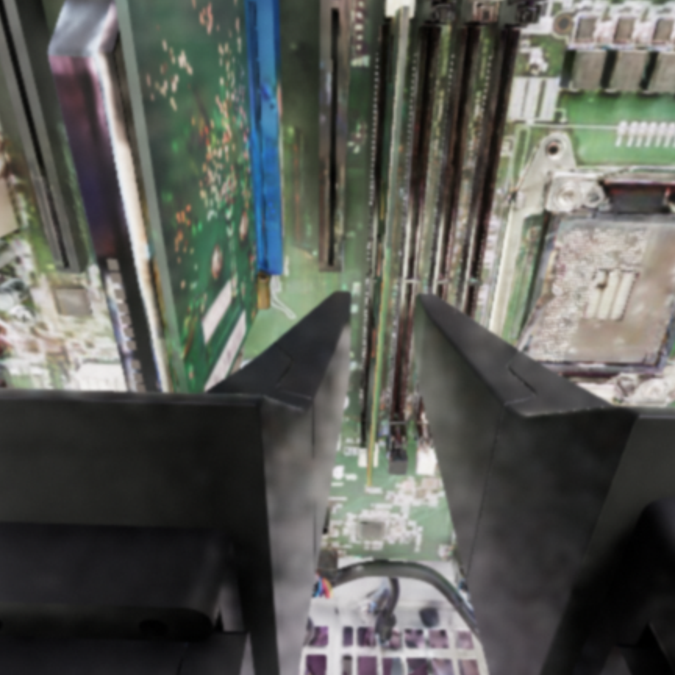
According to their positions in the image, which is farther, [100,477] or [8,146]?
[8,146]

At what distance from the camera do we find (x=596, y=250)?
0.14 meters

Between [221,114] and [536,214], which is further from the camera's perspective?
[536,214]

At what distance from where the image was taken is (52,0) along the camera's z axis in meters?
0.11

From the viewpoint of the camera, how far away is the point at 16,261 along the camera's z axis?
0.15m

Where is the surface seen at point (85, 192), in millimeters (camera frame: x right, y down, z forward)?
(-40, -23, 71)

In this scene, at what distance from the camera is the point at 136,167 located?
70mm

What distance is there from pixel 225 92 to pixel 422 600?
274 mm

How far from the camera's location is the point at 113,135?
66mm

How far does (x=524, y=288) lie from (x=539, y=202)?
3.0 cm

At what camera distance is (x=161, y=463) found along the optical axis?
0.139ft

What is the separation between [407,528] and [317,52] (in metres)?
0.20

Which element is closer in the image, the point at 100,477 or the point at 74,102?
the point at 100,477

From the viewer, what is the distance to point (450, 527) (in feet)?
0.72

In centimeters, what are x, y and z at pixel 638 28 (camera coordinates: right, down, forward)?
(7.9, -8.2, 11.1)

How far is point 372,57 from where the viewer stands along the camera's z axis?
4.61 inches

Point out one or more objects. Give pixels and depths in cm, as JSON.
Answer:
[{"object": "memory module", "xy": [378, 346], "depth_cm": 12.8}]

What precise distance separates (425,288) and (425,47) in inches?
2.89
